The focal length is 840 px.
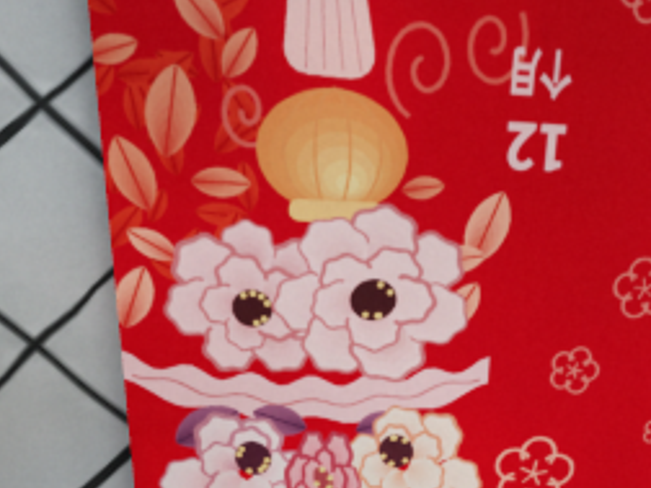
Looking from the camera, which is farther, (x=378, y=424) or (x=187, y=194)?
(x=378, y=424)

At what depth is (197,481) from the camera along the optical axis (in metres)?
0.221

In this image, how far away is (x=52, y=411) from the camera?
0.219 m

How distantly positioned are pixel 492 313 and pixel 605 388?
40 millimetres

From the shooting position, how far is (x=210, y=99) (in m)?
0.192

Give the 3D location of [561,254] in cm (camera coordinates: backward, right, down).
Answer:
(-21.0, 5.9, 0.3)

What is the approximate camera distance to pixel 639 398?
0.225 metres

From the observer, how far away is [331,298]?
0.209 metres

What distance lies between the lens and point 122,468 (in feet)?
0.742

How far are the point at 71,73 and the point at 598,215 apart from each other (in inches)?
5.11

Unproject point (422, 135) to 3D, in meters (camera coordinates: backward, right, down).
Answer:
(-0.198, 0.023, -0.025)

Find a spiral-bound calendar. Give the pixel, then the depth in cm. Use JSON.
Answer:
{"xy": [352, 360], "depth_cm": 21.4}

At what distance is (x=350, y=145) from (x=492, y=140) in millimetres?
34

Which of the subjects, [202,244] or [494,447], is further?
[494,447]

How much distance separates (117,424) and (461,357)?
93 millimetres

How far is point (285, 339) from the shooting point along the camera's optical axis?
0.211 metres

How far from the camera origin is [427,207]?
20.4cm
